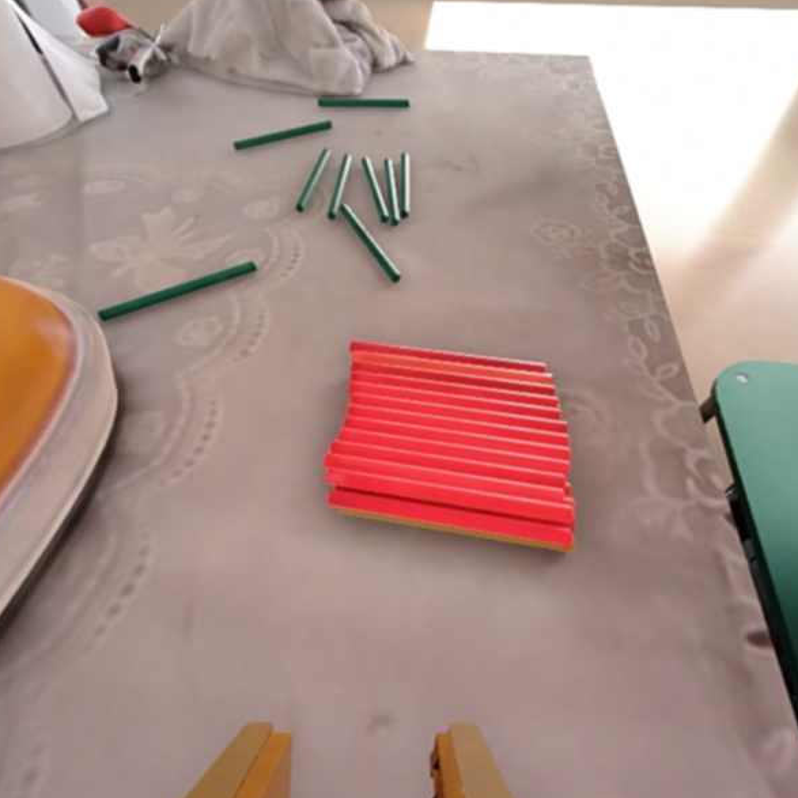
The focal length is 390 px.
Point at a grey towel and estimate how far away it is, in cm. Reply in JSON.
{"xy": [303, 27], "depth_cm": 32.2}
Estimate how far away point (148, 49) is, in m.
0.334
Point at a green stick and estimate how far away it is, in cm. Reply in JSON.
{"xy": [142, 302], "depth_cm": 18.5}
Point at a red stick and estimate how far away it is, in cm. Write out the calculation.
Pixel: (465, 495)
Edge pixels: (326, 475), (573, 515)
Apparent size = √((573 − 326)² + (515 − 475)²) = 250 px
True size ≈ 7.5 cm
Depth = focal length × true size / apparent size = 390 × 7.5 / 250 = 11.7 cm
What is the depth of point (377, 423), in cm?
13.3
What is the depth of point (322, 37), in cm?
32.2
